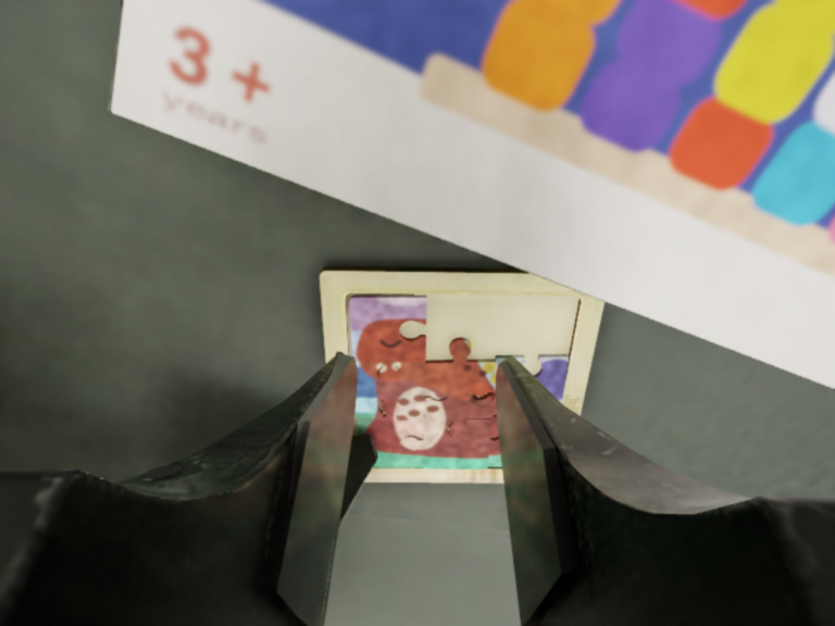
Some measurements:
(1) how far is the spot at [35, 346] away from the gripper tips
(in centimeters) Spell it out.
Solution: Seventeen centimetres.
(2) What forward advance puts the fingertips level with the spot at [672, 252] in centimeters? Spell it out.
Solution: Two centimetres.
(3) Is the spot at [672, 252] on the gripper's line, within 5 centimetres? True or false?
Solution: False.
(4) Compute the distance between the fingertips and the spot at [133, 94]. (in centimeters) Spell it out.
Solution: Nine centimetres.
